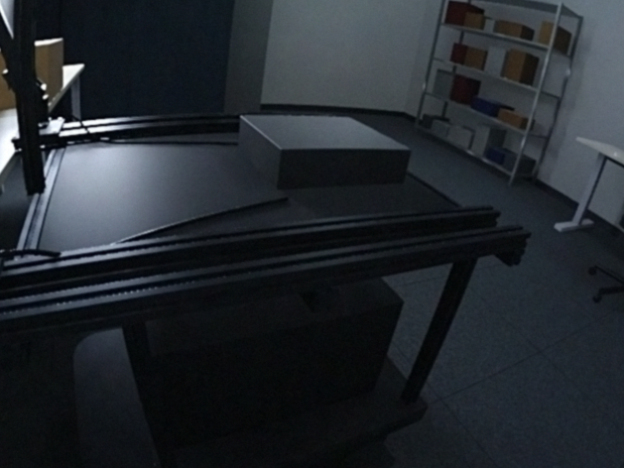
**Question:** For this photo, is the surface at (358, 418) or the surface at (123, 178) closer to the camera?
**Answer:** the surface at (123, 178)

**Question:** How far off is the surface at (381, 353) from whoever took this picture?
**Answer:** 854 millimeters

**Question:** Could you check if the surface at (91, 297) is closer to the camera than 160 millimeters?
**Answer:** no

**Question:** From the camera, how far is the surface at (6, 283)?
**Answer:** 338 millimeters

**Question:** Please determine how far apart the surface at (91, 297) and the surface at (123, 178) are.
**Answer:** 345 millimeters

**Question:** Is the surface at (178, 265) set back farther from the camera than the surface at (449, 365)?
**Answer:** no

